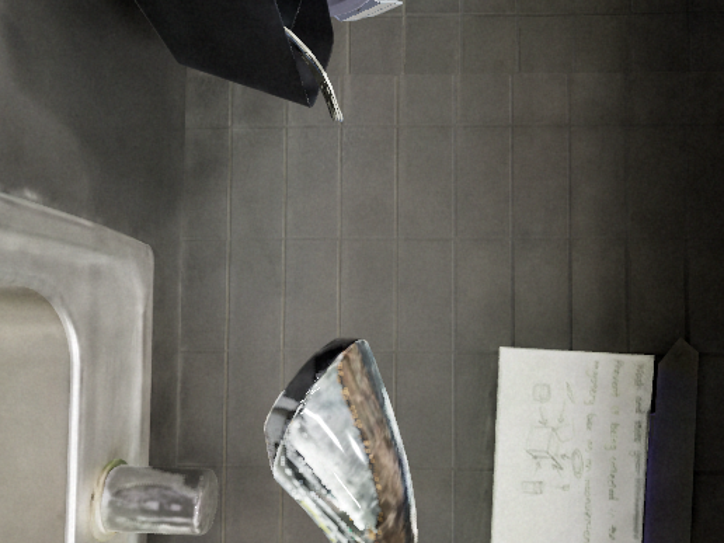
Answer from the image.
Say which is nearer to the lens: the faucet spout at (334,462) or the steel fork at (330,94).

the faucet spout

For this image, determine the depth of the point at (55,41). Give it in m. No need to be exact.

0.35 m

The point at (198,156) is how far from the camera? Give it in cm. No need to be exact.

54 cm

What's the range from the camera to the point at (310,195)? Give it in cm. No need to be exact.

52 cm

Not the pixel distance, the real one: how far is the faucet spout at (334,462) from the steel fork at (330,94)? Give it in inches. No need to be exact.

9 in

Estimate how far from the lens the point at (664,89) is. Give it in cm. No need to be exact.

50 cm

